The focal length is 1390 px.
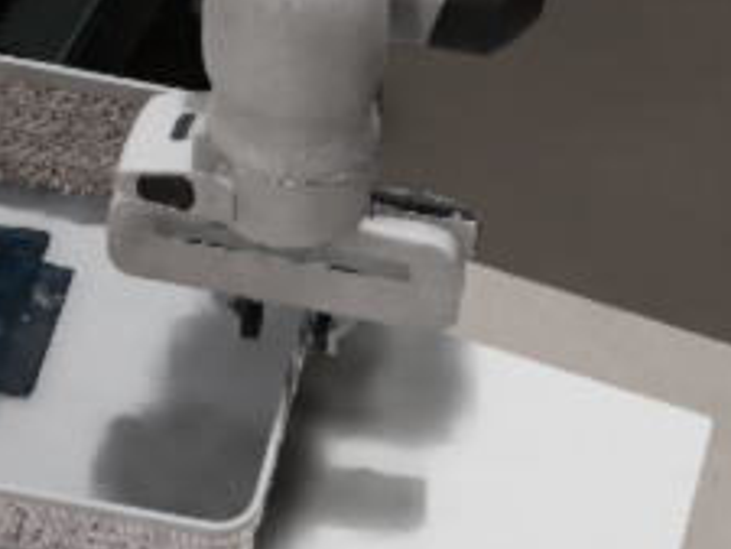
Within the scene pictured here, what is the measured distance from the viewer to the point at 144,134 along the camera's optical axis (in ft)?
2.457

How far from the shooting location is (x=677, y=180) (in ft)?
6.400

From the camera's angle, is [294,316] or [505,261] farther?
[505,261]

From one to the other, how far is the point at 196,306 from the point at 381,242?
0.896ft

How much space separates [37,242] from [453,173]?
3.283 ft

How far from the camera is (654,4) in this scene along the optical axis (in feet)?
7.052

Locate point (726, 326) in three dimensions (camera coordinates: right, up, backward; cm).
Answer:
(47.6, -6.7, -181.0)

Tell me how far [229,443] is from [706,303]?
41.57 inches

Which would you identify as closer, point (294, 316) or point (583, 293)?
point (294, 316)

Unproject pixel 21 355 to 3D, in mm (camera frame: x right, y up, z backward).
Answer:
(-230, -56, -955)

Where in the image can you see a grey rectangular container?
[157,446]

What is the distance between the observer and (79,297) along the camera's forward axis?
3.253ft

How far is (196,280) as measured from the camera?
0.802 metres

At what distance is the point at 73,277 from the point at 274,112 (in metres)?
0.379

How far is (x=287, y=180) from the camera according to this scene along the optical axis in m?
0.698

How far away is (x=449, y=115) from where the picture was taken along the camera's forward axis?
6.568 ft

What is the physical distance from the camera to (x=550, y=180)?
194.1cm
